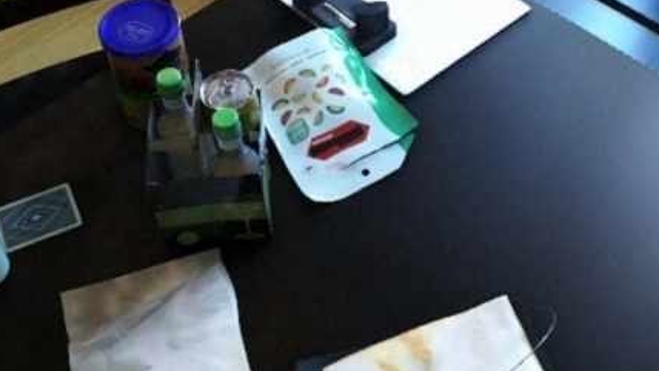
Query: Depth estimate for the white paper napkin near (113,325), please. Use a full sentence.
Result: The camera depth at the white paper napkin near (113,325) is 1.022 m.
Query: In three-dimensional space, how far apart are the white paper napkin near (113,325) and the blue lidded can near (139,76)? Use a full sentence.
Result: The direct distance between the white paper napkin near (113,325) and the blue lidded can near (139,76) works out to 0.268 m.
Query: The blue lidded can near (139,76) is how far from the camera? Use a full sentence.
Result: The camera depth at the blue lidded can near (139,76) is 1.105 m.
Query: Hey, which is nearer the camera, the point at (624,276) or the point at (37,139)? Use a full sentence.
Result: Out of the point at (624,276) and the point at (37,139), closest to the camera is the point at (624,276).
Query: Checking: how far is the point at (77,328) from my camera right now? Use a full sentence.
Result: The point at (77,328) lies at roughly 1.023 m from the camera.
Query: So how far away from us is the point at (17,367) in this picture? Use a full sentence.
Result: In this image, the depth of the point at (17,367) is roughly 1.003 m.
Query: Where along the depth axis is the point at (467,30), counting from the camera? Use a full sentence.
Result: In camera coordinates, the point at (467,30) has a depth of 1.233 m.
